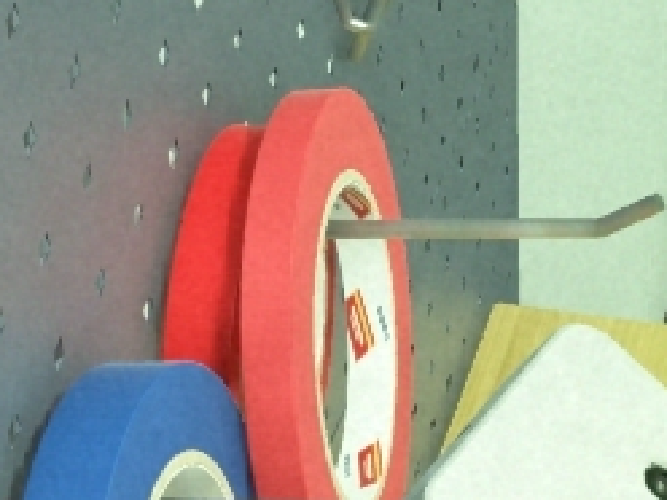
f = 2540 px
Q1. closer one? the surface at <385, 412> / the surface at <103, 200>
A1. surface at <103, 200>

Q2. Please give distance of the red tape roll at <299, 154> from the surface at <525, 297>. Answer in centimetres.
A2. 126.0

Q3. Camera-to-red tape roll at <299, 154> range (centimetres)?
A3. 53.2

